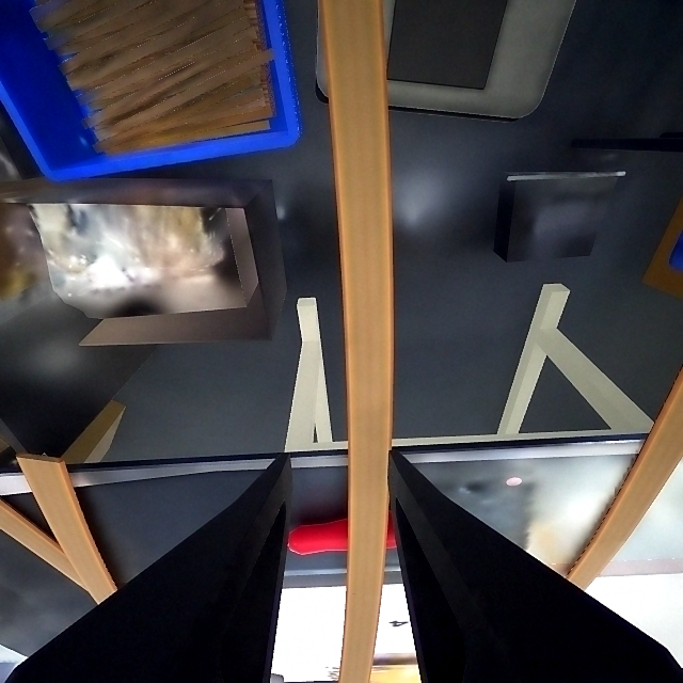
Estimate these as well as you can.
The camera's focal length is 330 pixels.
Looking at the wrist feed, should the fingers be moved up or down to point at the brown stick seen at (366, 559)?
Should be down.
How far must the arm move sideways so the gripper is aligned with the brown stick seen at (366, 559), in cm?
Roughly 1.3 cm to the right.
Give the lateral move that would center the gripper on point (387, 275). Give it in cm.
Close to 1.7 cm to the right.
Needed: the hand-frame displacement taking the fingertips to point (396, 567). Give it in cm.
3.5 cm to the right, 12.2 cm down and 4.6 cm forward to get there.
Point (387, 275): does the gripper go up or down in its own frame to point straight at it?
In the gripper's own frame, pointing straight at point (387, 275) requires the gripper to move up.
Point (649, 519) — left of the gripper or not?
No
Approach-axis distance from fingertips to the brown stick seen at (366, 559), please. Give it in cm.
Roughly 1.6 cm.
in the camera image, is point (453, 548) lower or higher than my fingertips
Point (453, 548) is lower in the camera image.
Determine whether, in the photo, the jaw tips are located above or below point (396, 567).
The jaw tips appear above point (396, 567) in the photo.
